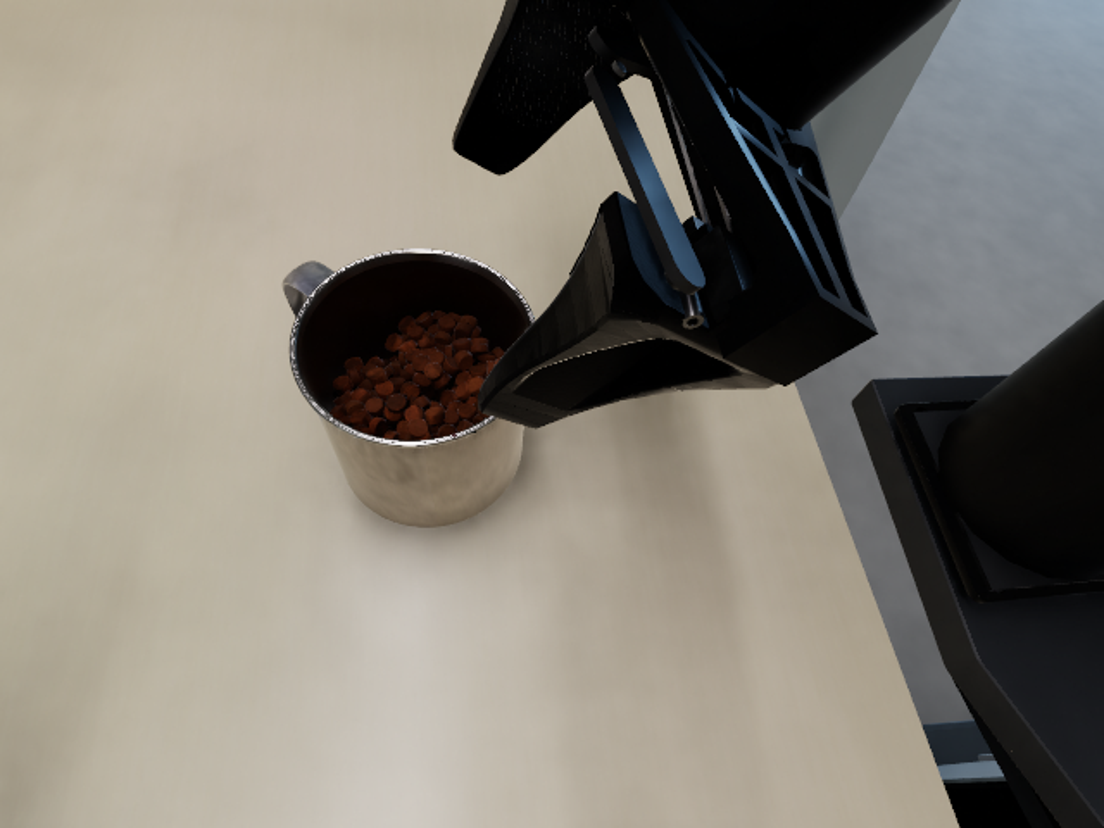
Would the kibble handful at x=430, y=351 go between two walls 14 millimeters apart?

No

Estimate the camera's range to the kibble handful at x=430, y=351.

Depth: 260 millimeters.

